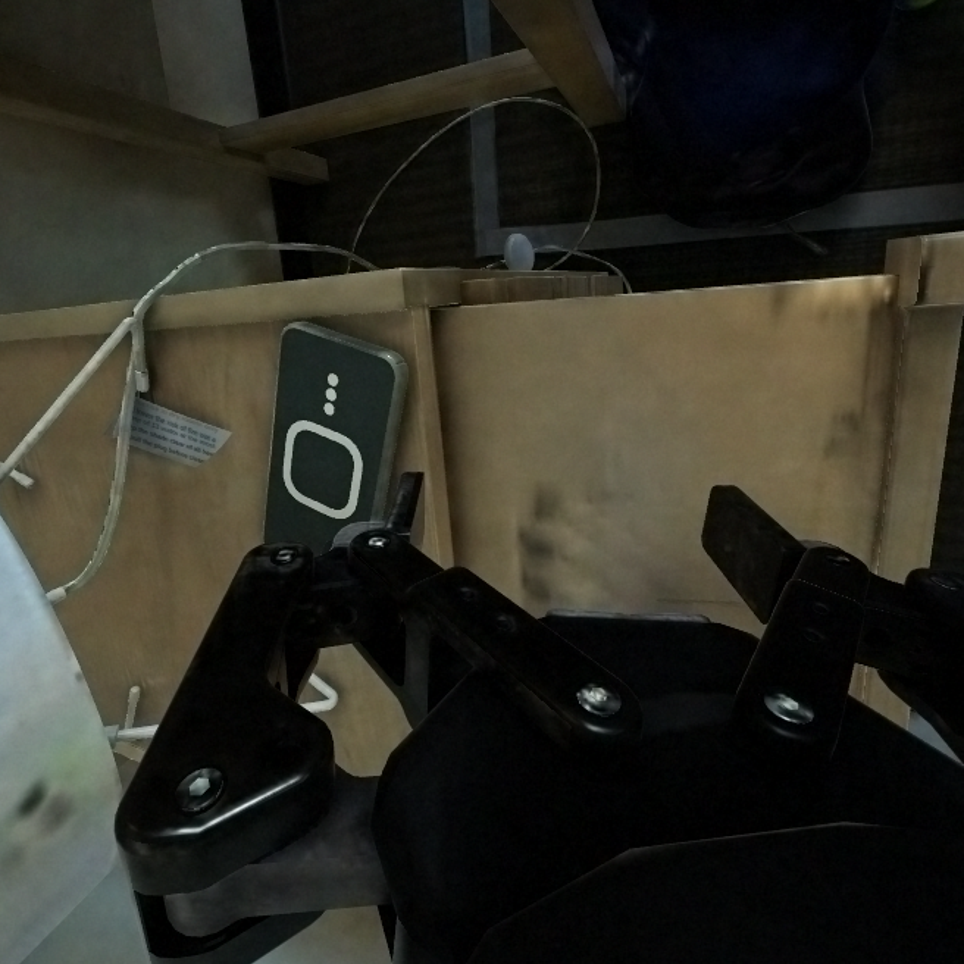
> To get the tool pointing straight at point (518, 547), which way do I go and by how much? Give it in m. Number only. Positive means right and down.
[-0.003, 0.087]
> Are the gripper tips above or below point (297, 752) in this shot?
Above.
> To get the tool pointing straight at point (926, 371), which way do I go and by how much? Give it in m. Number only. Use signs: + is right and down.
[0.146, -0.030]
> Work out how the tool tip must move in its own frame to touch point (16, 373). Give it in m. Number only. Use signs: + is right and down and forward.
[-0.379, 0.014, 0.218]
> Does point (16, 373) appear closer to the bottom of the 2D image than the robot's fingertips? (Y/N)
N.
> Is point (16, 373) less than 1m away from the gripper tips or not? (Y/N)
Y.
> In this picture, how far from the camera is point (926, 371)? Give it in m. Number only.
0.197
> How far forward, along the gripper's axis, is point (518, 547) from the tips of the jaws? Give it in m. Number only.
0.102
